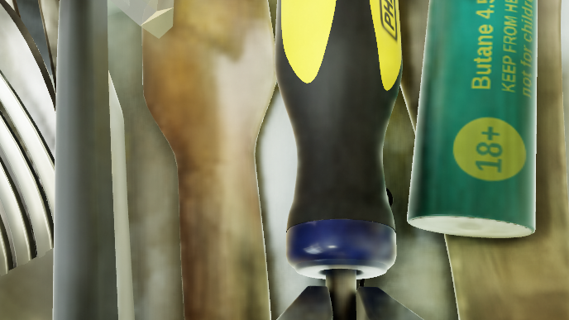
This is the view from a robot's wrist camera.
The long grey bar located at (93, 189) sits 90 millimeters from the camera.
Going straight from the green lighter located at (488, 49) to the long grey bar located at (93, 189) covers 86 millimeters.
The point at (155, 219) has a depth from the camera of 140 millimeters.
